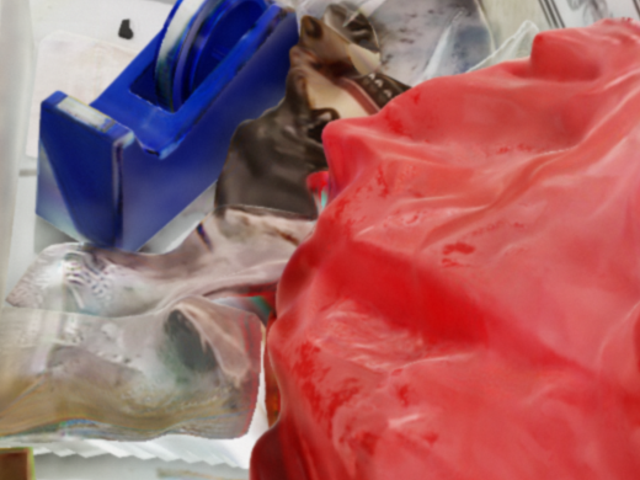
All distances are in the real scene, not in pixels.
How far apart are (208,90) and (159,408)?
0.182 m

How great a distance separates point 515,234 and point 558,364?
0.209 ft

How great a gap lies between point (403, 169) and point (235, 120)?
207 millimetres

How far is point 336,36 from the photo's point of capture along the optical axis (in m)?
0.769

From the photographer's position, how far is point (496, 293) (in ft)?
1.596

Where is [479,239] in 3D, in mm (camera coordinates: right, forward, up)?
(63, 509, 0)

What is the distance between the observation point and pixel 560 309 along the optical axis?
1.555 feet

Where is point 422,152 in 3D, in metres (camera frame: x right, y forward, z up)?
(0.048, 0.601, 0.041)

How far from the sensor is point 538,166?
21.03 inches

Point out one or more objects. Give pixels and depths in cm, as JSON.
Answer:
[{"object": "crumpled plastic wrap", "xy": [208, 369], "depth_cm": 62.9}]

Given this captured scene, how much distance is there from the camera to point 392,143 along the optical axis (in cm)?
60.3

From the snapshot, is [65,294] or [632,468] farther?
[65,294]

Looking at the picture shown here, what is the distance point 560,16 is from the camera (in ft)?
2.254

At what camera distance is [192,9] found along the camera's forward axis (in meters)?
0.704

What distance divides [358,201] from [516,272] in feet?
0.336

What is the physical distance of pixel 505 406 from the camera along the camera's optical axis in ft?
1.533

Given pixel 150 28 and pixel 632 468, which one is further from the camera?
pixel 150 28
